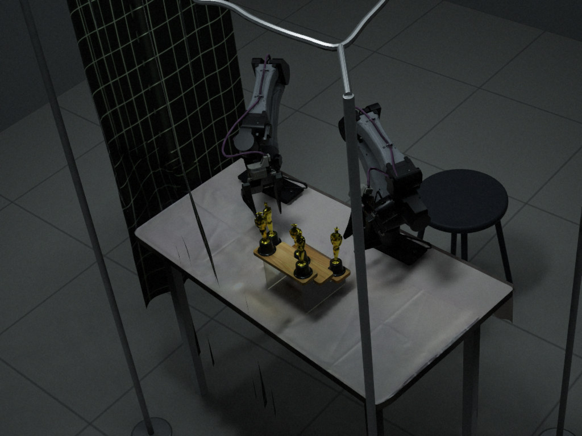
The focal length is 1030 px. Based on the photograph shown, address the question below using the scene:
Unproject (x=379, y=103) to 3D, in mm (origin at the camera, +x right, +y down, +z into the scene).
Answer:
(410, -528, 4760)

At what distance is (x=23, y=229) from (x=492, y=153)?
200.2 centimetres

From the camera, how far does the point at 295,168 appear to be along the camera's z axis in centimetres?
444.9

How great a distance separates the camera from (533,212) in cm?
408.6

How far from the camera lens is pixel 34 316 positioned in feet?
12.82

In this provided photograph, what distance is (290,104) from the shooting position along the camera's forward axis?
482.7 cm

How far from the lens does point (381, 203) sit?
2679mm

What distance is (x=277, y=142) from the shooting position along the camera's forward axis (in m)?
3.08

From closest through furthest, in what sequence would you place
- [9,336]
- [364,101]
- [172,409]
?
[172,409]
[9,336]
[364,101]

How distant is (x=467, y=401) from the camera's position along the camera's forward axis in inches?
120.26

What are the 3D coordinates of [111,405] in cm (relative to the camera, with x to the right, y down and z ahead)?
(-61.7, 64.2, 353.9)

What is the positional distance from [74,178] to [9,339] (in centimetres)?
133.6

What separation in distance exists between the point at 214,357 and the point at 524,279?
117.1cm

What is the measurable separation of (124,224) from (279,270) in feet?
5.61

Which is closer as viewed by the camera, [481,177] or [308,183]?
[481,177]

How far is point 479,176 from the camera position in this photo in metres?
3.56

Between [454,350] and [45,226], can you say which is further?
[45,226]
